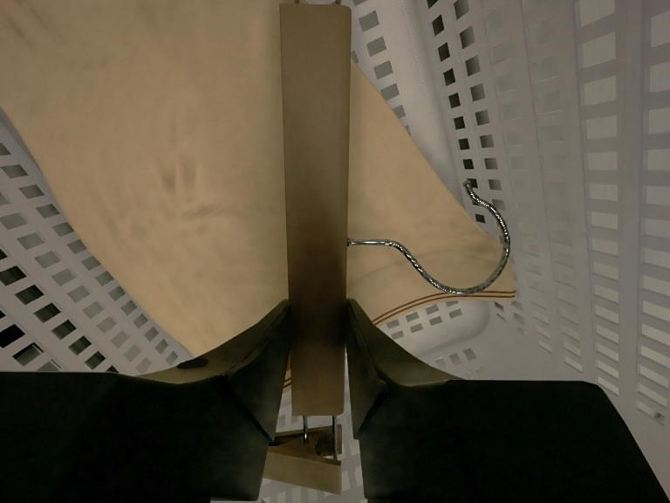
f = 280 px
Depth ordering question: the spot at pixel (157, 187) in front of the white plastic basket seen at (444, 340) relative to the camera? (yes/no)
Yes

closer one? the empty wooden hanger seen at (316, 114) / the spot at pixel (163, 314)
empty wooden hanger seen at (316, 114)

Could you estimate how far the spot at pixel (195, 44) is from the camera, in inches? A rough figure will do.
5

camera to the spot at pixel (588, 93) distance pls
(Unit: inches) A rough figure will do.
6

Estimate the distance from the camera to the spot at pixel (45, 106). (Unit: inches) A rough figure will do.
5

